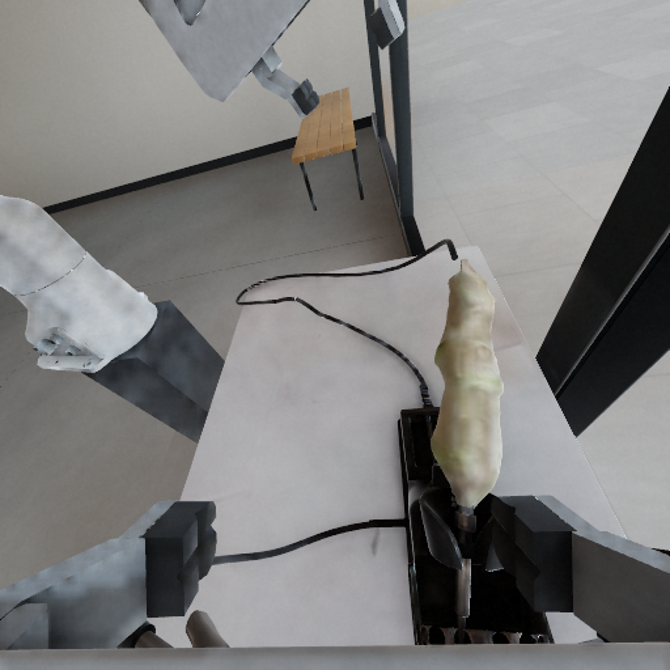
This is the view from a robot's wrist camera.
Sideways move to line up with the black cord at (454, 255), please.
Right 9.4 cm.
Distance from the end of the fingers to the pale lumpy handle at (471, 390), please.
13.1 cm.
Relative to the gripper's current aim, how far over and up or down is point (618, 278)?
Right 20.9 cm; up 9.6 cm.
How far should the end effector advance along its axis to be level with the black cord at (454, 255)?
16.4 cm.
Would the jaws have to travel up or down in the wrist-cam image to be aimed directly at the black cord at (454, 255)?
Up.
